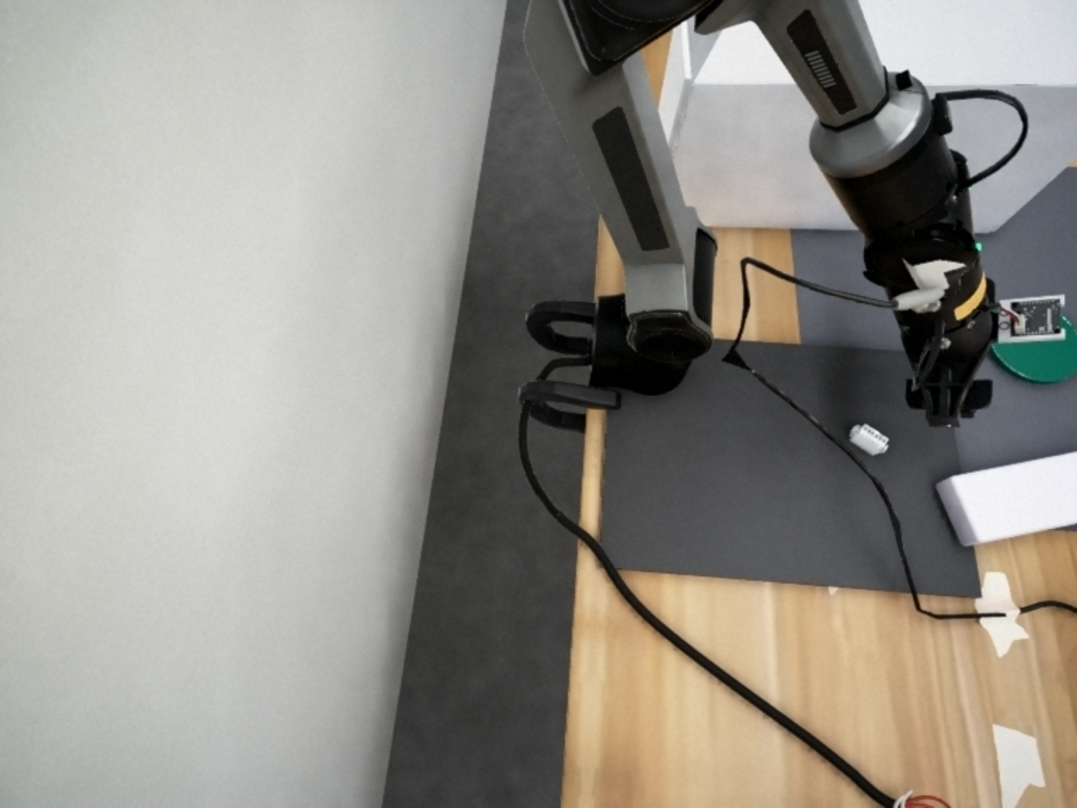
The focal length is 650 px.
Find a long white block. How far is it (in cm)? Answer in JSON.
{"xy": [1038, 488], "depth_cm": 53.2}
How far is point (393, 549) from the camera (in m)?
1.055
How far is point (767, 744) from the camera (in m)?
0.492
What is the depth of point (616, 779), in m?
0.484
